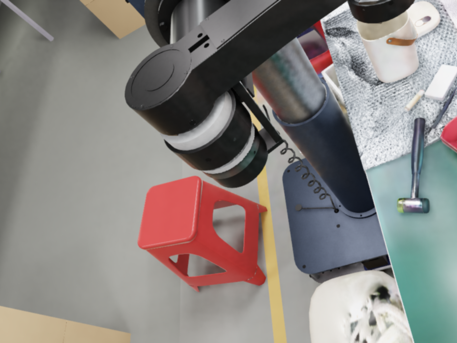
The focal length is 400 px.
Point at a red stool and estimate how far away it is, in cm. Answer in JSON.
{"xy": [191, 219], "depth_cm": 150.5}
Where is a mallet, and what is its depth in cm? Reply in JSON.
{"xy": [419, 207], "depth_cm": 81.8}
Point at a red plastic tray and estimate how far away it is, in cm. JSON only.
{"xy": [451, 135], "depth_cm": 84.9}
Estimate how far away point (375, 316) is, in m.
1.06
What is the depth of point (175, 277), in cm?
202.6
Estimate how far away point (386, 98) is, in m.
1.01
